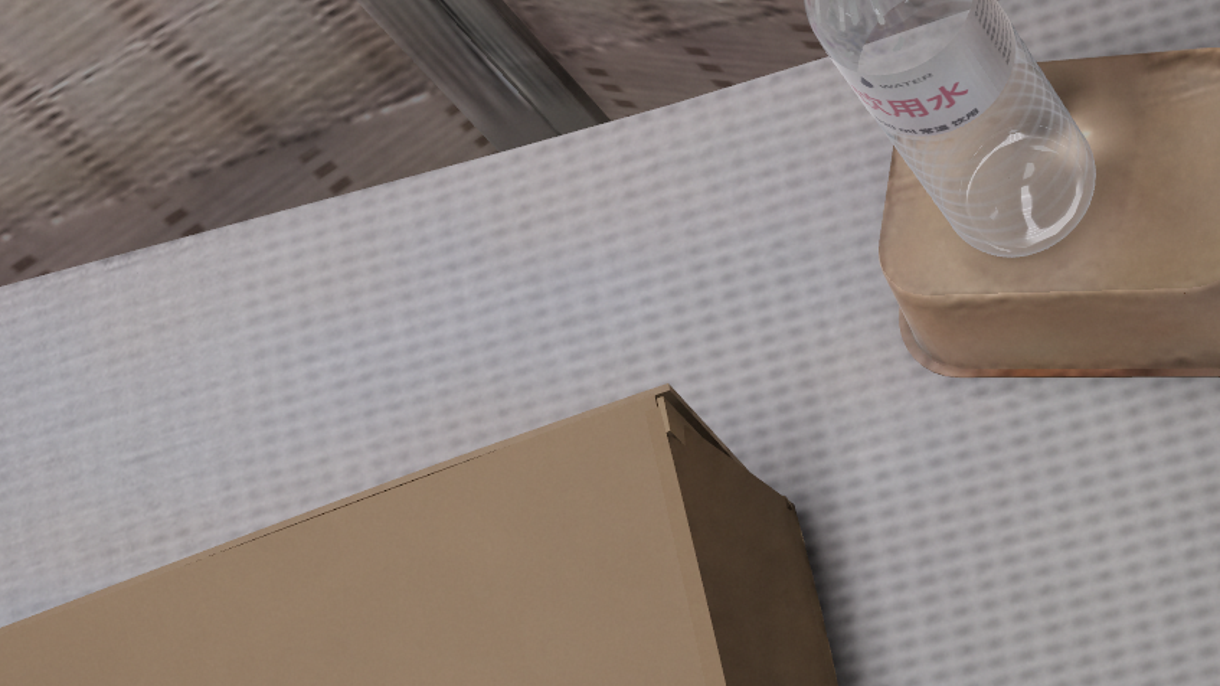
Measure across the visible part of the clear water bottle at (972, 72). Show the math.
Physical span ≈ 5.9 cm
Edge pixels: (885, 134), (1021, 38)
Span in pixels = √((1021 − 885)² + (134 − 38)²) = 166 px
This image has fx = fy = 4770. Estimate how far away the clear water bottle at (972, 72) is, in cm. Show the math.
Depth = focal length × physical span ÷ span in pixels = 4770 × 5.9 ÷ 166 = 169.5 cm
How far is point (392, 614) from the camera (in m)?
1.749
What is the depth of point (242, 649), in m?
1.771
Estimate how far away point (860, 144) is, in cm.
189.7
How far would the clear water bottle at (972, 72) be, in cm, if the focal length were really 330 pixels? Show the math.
Depth = focal length × physical span ÷ span in pixels = 330 × 5.9 ÷ 166 = 11.7 cm
